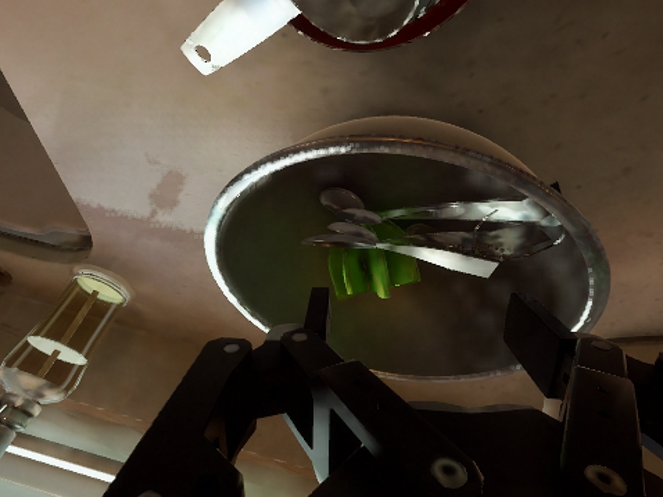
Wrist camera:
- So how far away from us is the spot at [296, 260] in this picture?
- 28.3 cm
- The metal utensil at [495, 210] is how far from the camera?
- 18.6 cm
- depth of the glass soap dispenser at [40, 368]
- 36.1 cm
